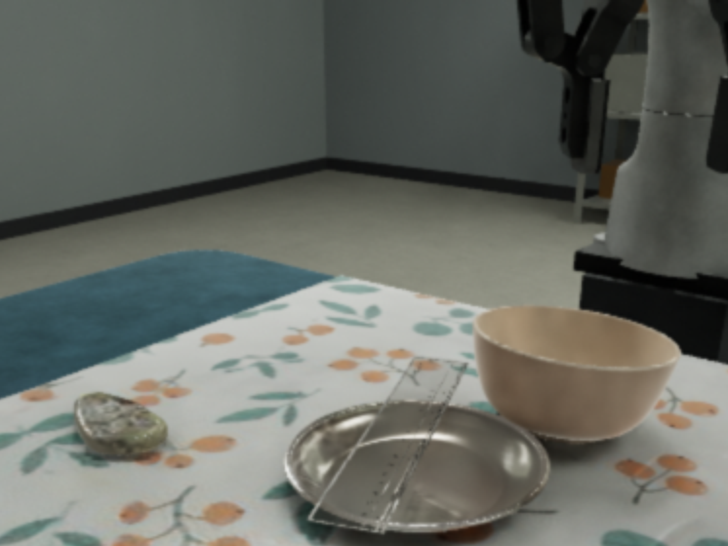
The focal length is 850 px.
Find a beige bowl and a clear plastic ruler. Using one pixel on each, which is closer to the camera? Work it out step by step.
Beige bowl: at (537, 381), depth ≈ 45.4 cm
Clear plastic ruler: at (434, 387), depth ≈ 53.4 cm
Comparison: 45.4 < 53.4
Closer to the camera: beige bowl
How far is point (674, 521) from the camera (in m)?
0.427
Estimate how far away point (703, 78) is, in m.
0.719
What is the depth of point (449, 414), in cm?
51.4
